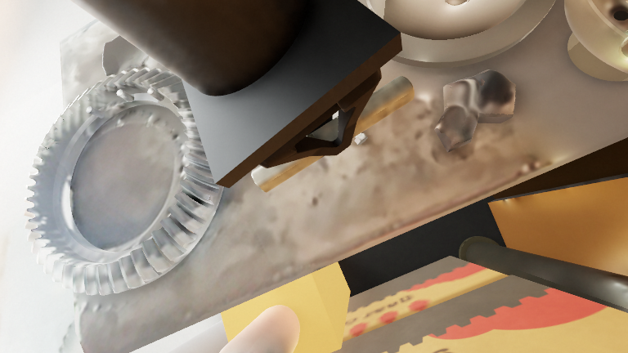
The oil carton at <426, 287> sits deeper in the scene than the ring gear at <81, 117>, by 30.9 centimeters.
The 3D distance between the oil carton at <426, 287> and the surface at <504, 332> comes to 30.9 centimeters.
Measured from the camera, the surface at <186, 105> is 27.5 centimeters away.
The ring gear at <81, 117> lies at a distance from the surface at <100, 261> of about 20.4 centimeters.
